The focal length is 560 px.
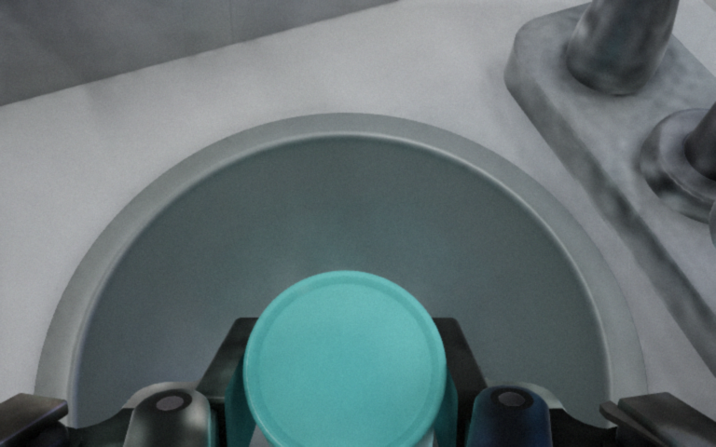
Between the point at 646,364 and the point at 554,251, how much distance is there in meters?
0.04

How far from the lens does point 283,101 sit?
205 millimetres

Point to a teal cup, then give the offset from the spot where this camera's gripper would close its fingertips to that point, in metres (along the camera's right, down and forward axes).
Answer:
(308,363), offset (-0.007, -0.005, -0.028)

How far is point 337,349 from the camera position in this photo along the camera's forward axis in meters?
0.11

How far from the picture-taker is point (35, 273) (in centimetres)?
17.0

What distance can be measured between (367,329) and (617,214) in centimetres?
9.9

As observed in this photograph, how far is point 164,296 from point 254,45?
0.10 m

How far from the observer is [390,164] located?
20.1 cm

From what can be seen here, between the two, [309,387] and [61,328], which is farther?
[61,328]

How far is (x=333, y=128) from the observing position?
0.19 metres

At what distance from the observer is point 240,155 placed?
18.8 cm

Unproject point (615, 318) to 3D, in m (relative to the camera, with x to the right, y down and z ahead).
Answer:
(0.072, 0.027, 0.158)

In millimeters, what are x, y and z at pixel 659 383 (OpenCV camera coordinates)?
(82, 43, 152)

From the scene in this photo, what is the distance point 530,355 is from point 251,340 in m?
0.11

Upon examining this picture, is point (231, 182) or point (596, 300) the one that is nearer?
point (596, 300)

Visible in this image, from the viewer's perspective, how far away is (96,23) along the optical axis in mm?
192

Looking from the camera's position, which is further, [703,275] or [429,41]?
[429,41]

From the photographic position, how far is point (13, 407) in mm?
87
